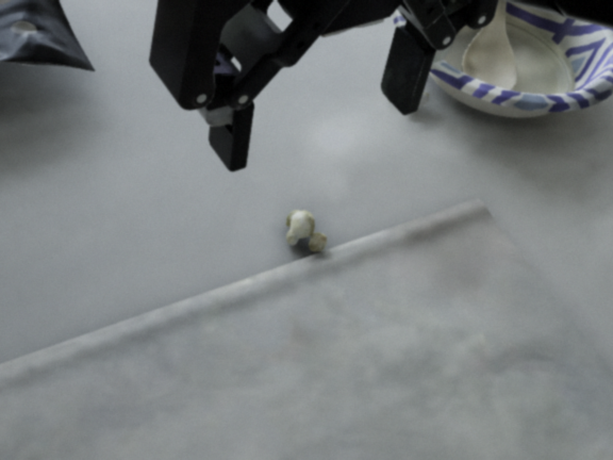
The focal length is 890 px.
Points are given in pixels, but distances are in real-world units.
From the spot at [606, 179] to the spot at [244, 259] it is 0.227 m.
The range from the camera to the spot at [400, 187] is 0.492 m.
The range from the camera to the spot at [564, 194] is 0.508 m.
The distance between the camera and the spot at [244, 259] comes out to 0.444 m.
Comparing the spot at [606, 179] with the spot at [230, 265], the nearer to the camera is the spot at [230, 265].
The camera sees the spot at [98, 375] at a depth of 0.388 m.
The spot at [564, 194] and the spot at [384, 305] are 0.145 m apart.
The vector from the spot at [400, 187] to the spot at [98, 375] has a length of 0.196 m.
